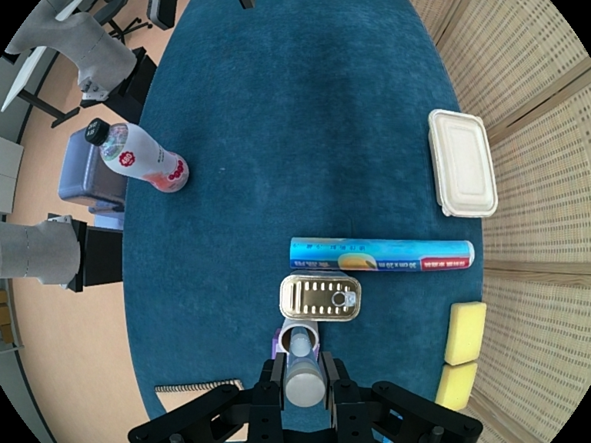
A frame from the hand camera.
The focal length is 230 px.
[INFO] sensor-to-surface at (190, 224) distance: 37.3 cm
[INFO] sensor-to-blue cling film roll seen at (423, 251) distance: 30.4 cm
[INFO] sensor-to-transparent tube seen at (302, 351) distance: 14.5 cm
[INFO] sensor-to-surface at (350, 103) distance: 37.9 cm
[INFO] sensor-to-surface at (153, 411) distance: 33.5 cm
